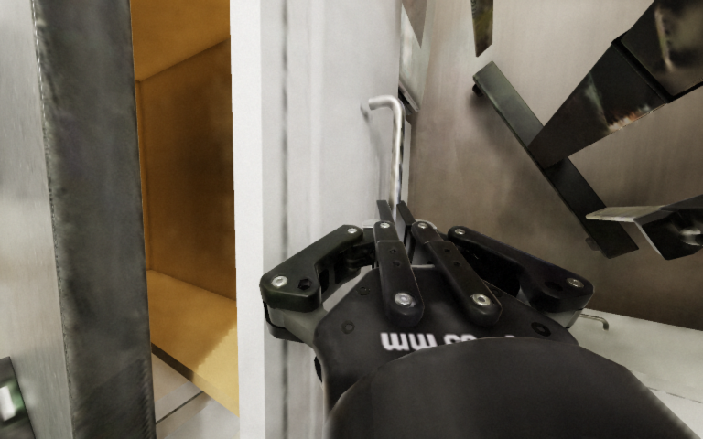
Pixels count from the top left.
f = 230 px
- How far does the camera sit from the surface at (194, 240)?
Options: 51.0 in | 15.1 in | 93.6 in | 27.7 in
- 15.1 in
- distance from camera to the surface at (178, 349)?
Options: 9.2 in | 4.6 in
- 9.2 in
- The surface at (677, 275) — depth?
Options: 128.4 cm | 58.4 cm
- 58.4 cm
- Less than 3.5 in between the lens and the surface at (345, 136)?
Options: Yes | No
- No
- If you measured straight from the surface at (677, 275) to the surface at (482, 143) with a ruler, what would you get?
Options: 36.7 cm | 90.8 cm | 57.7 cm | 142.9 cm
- 57.7 cm
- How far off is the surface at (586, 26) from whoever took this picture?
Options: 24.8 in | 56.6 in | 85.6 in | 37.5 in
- 24.8 in
